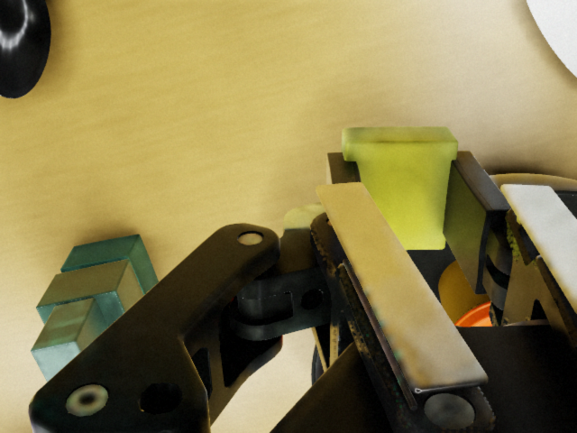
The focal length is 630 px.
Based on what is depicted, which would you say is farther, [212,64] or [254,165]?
[254,165]

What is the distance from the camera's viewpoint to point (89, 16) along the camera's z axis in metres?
0.264

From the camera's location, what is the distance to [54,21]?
26.5 cm

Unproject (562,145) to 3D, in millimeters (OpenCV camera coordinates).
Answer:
(128, -33, 293)

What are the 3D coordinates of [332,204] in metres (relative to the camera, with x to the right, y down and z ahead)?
(0.008, -0.002, 0.118)

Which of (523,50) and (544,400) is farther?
(523,50)

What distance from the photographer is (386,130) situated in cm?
16.6

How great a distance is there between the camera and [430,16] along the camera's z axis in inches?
10.42

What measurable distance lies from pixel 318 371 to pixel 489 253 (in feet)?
0.528

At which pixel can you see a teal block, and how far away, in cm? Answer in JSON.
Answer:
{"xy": [108, 252], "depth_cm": 30.1}

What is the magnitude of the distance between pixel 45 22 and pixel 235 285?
0.196 m

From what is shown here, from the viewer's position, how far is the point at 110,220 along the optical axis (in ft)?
1.022

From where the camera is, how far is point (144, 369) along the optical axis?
0.089m

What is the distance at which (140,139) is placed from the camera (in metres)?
0.291

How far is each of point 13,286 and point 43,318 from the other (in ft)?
0.224

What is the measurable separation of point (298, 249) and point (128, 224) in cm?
20.1

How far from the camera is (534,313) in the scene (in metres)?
0.108

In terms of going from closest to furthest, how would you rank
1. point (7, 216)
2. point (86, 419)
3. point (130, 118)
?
point (86, 419) → point (130, 118) → point (7, 216)
